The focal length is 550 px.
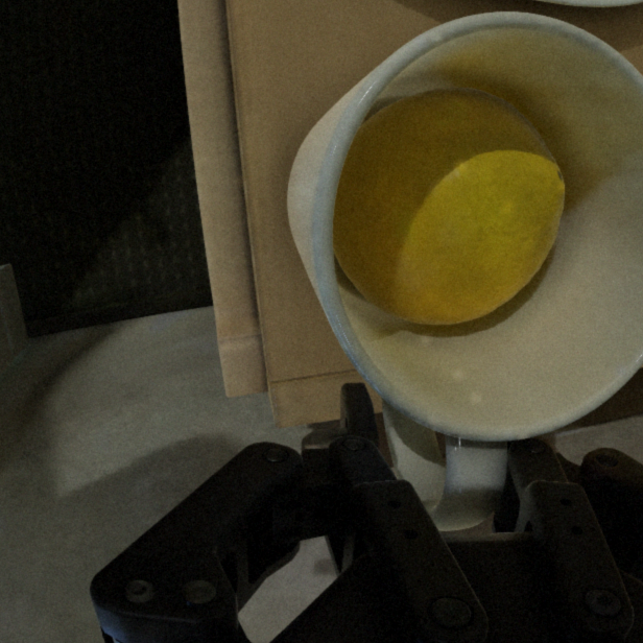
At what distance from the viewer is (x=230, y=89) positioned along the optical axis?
205mm

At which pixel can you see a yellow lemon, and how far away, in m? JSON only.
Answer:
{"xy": [454, 217], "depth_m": 0.128}

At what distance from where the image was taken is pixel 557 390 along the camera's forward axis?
0.13m

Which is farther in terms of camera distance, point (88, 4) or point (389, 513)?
point (88, 4)

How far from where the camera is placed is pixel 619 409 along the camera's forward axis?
396 millimetres

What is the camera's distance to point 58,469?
38.3 cm

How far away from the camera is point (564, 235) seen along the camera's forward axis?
0.16m

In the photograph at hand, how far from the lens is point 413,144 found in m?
0.13

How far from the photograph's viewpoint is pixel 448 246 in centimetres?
13.2

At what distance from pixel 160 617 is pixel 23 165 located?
36.30 inches

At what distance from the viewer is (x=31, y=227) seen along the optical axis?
2.721 feet

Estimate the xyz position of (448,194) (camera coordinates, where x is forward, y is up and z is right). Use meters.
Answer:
(0.127, 0.031, 0.030)

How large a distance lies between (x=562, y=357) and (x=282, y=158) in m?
0.11

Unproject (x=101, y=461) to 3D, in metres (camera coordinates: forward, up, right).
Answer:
(0.391, -0.105, -0.170)

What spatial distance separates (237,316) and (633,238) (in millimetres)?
155

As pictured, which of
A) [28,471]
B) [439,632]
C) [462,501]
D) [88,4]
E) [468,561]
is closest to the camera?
[439,632]

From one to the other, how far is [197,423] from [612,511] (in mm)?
372
